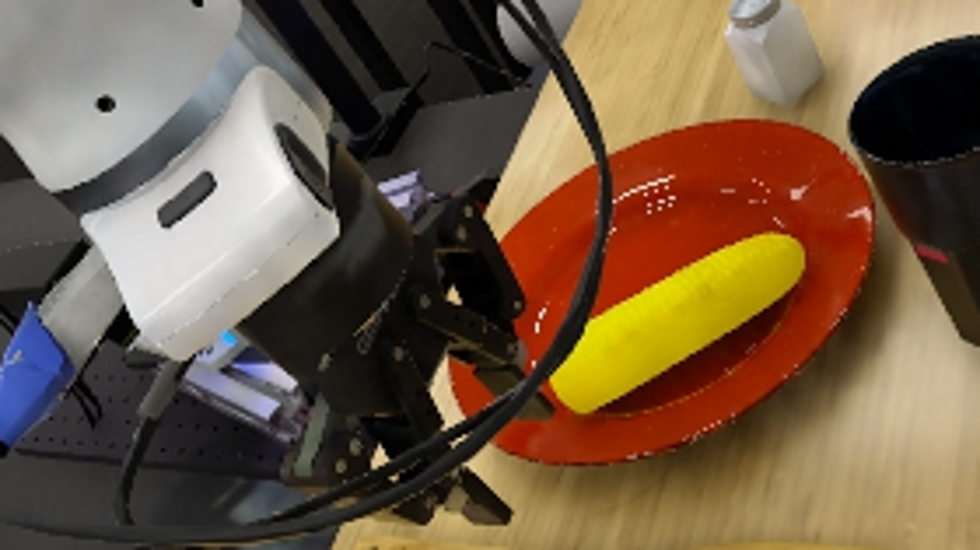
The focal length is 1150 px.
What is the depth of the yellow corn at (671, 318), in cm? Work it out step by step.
Real span ≈ 14.7 cm
Endpoints: (553, 390), (797, 244)
Span in pixels = sqrt((797 - 553)^2 + (390 - 244)^2) = 284 px
Depth = focal length * real span / span in pixels = 1150 * 14.7 / 284 = 59.5 cm
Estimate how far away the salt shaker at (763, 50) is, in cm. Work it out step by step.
Real span ≈ 4.6 cm
Endpoints: (738, 63), (808, 28)
Span in pixels = sqrt((808 - 738)^2 + (63 - 28)^2) = 78 px
Depth = focal length * real span / span in pixels = 1150 * 4.6 / 78 = 67.8 cm
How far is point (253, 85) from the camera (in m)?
0.346
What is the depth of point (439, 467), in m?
0.310
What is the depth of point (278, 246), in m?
0.319
